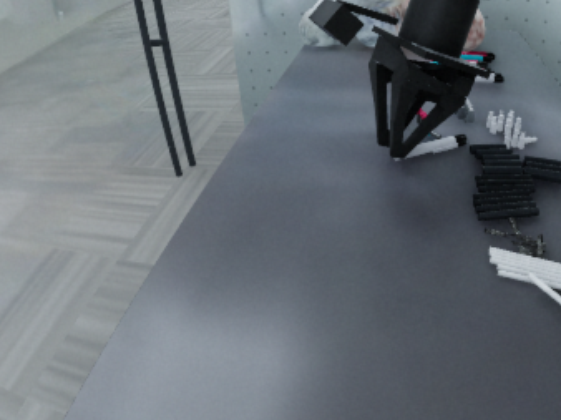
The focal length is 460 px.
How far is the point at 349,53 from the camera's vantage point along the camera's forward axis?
67.9cm

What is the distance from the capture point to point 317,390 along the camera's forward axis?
234 mm

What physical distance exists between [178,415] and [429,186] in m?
0.265

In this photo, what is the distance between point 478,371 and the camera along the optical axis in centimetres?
22.7

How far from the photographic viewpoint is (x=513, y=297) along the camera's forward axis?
0.263m

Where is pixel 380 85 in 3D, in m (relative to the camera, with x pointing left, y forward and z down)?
(-0.087, 0.382, -0.108)

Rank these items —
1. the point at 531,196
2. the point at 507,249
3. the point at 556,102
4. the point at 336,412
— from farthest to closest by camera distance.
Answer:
the point at 556,102
the point at 531,196
the point at 507,249
the point at 336,412

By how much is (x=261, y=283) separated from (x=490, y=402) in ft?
0.535

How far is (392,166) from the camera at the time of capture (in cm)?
40.4

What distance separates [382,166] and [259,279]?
16.7cm

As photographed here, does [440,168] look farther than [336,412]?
Yes

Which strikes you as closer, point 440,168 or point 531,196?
point 531,196

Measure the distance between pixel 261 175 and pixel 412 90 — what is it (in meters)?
0.154

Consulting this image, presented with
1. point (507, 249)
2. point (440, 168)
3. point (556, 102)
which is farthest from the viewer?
point (556, 102)

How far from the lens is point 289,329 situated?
0.271 metres

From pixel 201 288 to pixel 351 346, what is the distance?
0.110m

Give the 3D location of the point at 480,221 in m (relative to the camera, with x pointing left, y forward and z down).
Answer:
(-0.152, 0.328, 0.011)

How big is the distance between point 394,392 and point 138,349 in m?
0.153

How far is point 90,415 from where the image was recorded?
23.0 centimetres

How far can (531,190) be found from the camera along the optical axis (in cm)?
34.1

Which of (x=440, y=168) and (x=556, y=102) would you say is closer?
(x=440, y=168)

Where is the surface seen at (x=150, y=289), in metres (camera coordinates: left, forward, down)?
(0.091, 0.310, 0.056)

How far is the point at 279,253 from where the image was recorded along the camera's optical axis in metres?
0.328
